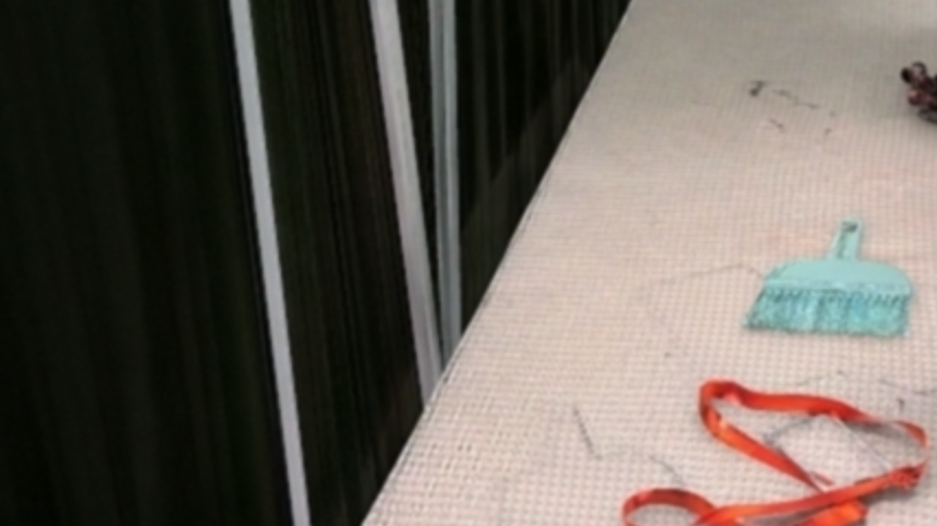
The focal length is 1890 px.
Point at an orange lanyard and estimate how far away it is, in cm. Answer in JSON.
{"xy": [843, 481], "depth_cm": 124.3}
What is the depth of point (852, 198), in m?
1.63
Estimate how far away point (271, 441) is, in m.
1.15
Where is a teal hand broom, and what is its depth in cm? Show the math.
Position in the image: (856, 296)
Edge pixels: (768, 272), (908, 278)
Apparent span = sqrt((908 - 768)**2 + (278 - 272)**2) = 140 px
True span ~ 11.0 cm
Distance = focal length * true span / apparent span = 1890 * 11.0 / 140 = 148.5 cm
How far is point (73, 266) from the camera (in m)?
0.92
